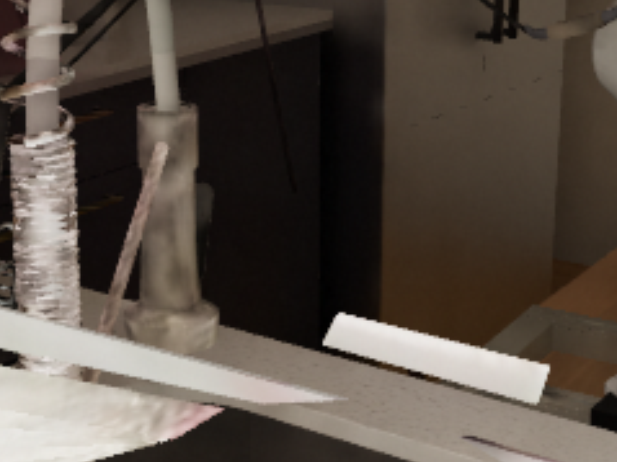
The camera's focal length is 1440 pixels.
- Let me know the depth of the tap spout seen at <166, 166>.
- 74.6 cm
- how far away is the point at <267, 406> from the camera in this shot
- 112.2 cm
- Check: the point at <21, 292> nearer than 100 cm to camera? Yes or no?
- Yes
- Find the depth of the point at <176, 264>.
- 76.1 cm
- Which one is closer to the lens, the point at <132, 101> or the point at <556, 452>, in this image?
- The point at <556, 452>
